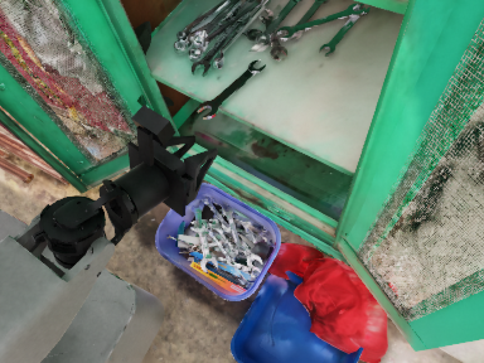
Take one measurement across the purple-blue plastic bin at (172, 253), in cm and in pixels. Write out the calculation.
Physical size: about 30.4 cm
Opposite edges: (169, 212), (267, 271)
Size in pixels = sqrt((267 - 169)^2 + (271 - 212)^2) = 114 px
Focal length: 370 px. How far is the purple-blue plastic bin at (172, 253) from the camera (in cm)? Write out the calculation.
Depth = focal length * physical size / size in pixels = 370 * 30.4 / 114 = 98.7 cm
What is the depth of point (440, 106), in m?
0.332
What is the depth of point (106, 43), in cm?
68.8
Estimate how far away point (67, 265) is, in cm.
41.2
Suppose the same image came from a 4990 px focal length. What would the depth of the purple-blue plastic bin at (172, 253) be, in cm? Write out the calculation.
Depth = focal length * physical size / size in pixels = 4990 * 30.4 / 114 = 1330.7 cm
